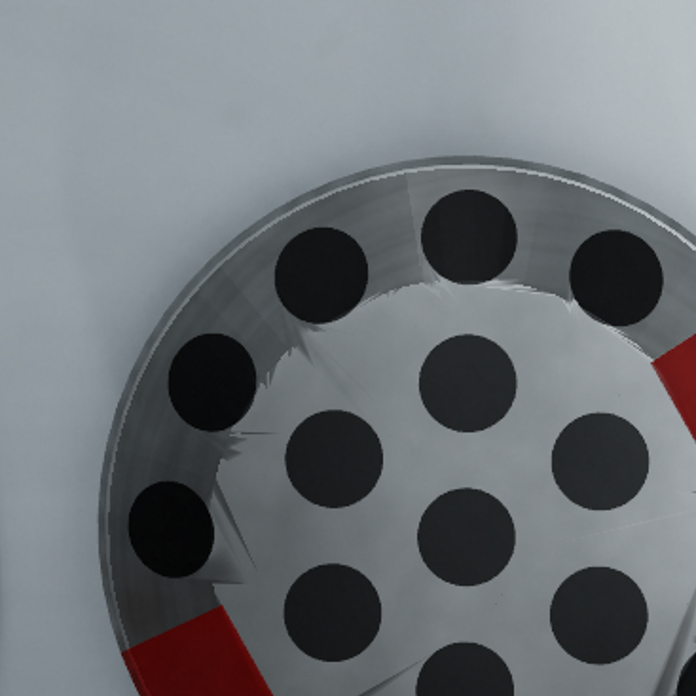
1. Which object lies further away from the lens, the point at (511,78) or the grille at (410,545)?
The point at (511,78)
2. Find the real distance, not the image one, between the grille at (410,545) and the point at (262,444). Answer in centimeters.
1.5 centimeters
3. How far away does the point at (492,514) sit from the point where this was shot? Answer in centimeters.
13.2 centimeters
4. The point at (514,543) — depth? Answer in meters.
0.132 meters
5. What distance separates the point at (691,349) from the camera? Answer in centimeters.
13.2 centimeters
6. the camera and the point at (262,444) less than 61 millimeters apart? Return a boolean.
False
